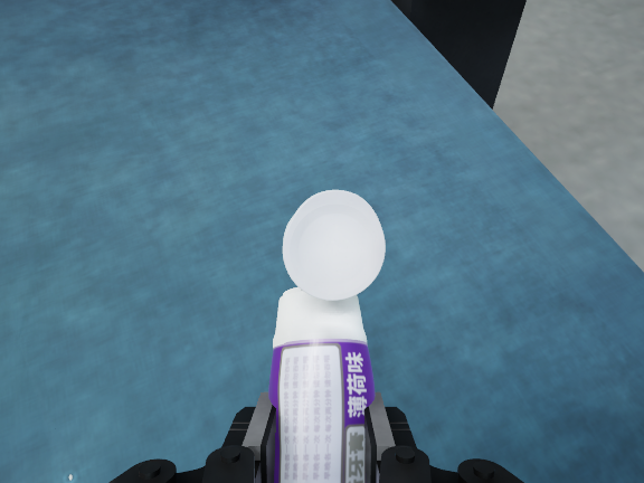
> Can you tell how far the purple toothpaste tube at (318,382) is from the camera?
0.145 metres.
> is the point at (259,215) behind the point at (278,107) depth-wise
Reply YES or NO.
NO.
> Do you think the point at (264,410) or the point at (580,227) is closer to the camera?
The point at (264,410).
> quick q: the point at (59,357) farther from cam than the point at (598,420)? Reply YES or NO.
YES.
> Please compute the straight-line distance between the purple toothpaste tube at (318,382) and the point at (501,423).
0.140 metres.
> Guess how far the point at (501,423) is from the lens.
0.239 metres.
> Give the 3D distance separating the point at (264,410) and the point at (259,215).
0.187 metres.
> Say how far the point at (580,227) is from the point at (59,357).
0.324 metres.
